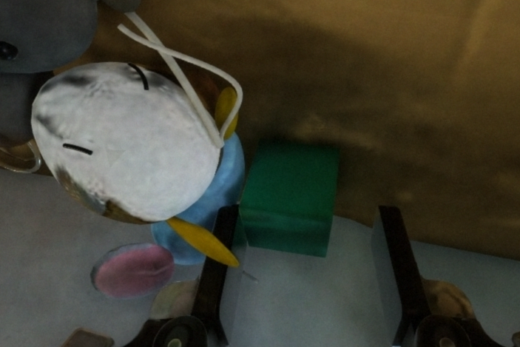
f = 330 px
How far apart are the jaw tips and pixel (420, 214)?
Options: 17.4 centimeters | 7.2 centimeters | 4.6 centimeters | 11.2 centimeters
=> 4.6 centimeters
How far apart are the jaw tips and pixel (322, 120)?
Options: 1.9 centimeters | 3.6 centimeters | 7.0 centimeters
=> 3.6 centimeters
